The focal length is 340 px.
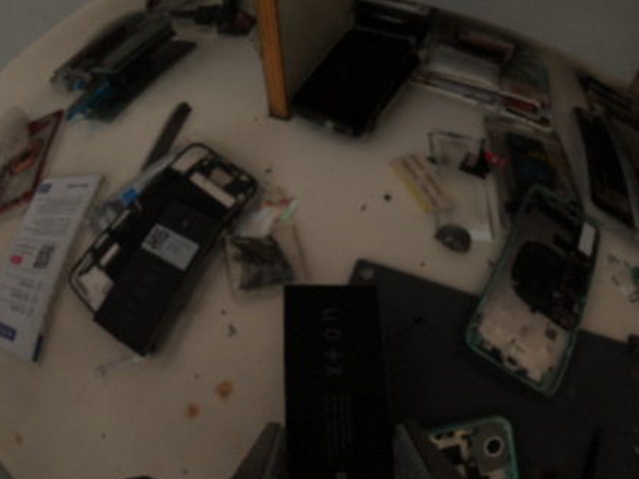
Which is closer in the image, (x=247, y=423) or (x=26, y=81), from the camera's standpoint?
(x=247, y=423)

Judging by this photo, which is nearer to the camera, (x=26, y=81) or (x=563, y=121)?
(x=563, y=121)

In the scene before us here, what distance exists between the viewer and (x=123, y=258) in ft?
0.688

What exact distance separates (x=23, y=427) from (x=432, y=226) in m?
0.333

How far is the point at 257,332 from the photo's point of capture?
195 millimetres

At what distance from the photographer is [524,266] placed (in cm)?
20.4

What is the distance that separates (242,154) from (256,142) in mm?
16

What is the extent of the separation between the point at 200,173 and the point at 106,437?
19.7cm

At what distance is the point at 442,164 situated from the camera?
25.7cm

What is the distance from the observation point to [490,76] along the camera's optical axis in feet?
1.000

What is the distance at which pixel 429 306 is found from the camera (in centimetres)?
19.7

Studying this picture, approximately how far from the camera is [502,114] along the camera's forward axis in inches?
11.27

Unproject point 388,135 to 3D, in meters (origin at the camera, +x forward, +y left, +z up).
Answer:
(0.274, -0.058, 0.088)

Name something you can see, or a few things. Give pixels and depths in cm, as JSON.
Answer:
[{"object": "clamp fixture", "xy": [121, 73], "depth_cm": 28.7}, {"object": "black battery", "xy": [333, 403], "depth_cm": 12.9}, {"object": "white printed packet", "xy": [60, 199], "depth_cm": 24.5}, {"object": "black phone", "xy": [399, 82], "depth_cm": 29.8}]

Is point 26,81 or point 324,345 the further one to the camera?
point 26,81

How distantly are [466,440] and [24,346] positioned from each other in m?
0.302

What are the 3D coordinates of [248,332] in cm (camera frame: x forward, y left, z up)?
(19.5, 4.2, -5.5)

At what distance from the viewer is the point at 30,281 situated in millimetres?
206
